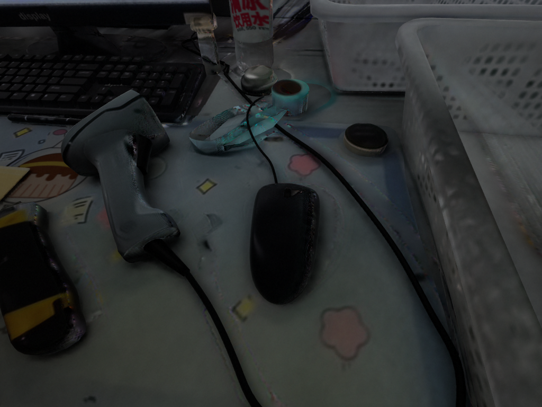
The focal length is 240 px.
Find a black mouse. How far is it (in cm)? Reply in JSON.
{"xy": [288, 230], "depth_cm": 19.1}
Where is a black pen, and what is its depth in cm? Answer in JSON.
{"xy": [60, 121], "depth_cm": 32.5}
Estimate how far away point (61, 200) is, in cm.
25.6
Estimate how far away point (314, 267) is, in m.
0.21
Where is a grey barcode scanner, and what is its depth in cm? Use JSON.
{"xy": [122, 124], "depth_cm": 24.4}
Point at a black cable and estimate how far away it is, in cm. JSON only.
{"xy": [451, 350], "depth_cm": 15.6}
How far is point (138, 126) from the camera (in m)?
0.25
